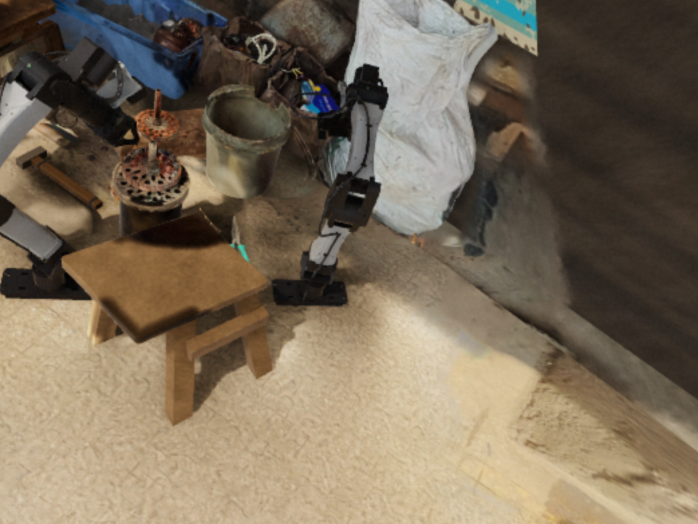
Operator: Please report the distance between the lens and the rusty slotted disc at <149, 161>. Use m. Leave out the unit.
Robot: 1.27
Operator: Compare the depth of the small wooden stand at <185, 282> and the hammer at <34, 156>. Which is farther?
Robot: hammer
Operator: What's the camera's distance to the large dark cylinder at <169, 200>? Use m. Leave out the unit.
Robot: 1.27
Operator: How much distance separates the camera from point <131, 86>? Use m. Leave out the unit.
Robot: 1.12
